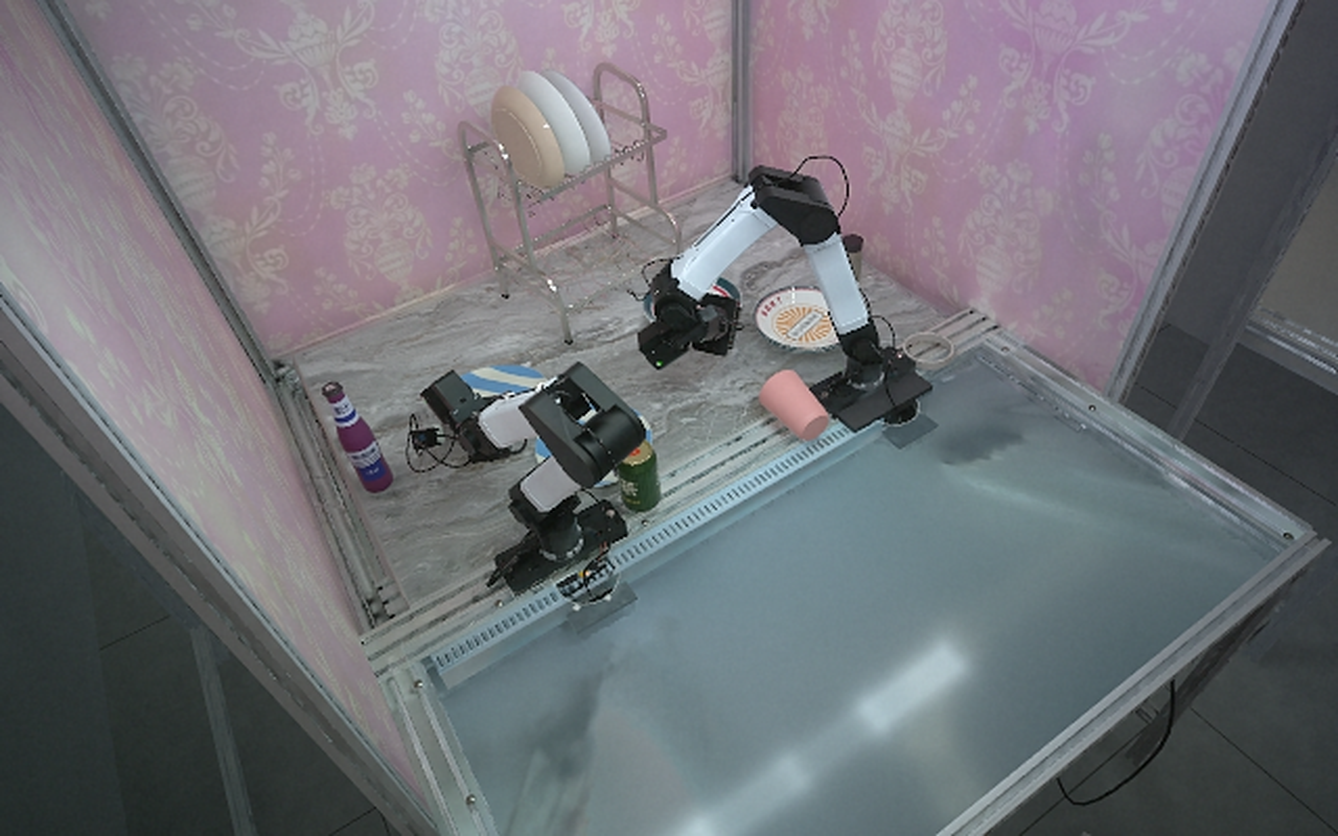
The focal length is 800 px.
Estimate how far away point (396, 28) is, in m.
1.424
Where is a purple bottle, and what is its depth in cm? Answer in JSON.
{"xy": [360, 454], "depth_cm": 128.6}
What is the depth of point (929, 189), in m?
1.549
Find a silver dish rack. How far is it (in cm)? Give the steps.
Position in the image: (651, 201)
Opposite edges: (487, 245), (654, 174)
Size in the image = sqrt((654 - 487)^2 + (245 - 174)^2) = 181 px
Physical size ≈ 36.5 cm
Distance from the camera = focal length * physical size / size in the image = 800 * 36.5 / 181 = 161.3 cm
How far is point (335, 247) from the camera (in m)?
1.592
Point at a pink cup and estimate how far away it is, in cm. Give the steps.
Position in the image: (795, 410)
Opposite edges: (769, 379), (822, 432)
Size in the image = sqrt((822 - 769)^2 + (432 - 379)^2) = 75 px
Physical size ≈ 12.6 cm
Distance from the camera = focal length * physical size / size in the image = 800 * 12.6 / 75 = 134.4 cm
